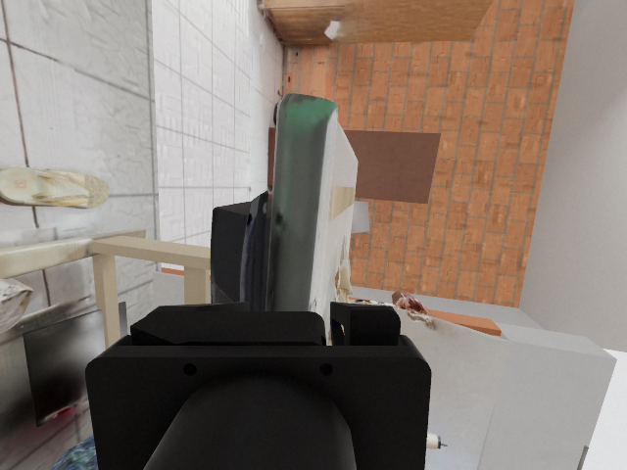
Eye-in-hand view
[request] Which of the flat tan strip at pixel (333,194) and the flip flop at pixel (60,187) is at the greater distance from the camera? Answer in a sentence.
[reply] Measured from the camera, the farther of the flat tan strip at pixel (333,194) and the flip flop at pixel (60,187) is the flip flop.
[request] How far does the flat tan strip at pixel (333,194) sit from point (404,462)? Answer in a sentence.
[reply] The vector from point (404,462) to the flat tan strip at pixel (333,194) has a length of 0.264 meters.
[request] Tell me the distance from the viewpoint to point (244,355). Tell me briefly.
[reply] The camera is separated from point (244,355) by 0.078 meters.
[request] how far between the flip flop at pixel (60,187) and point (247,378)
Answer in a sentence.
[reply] The distance separating the flip flop at pixel (60,187) and point (247,378) is roughly 0.869 meters.
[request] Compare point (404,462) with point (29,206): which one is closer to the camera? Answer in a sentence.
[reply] Point (404,462) and point (29,206) differ in depth, and the closer of them is point (404,462).
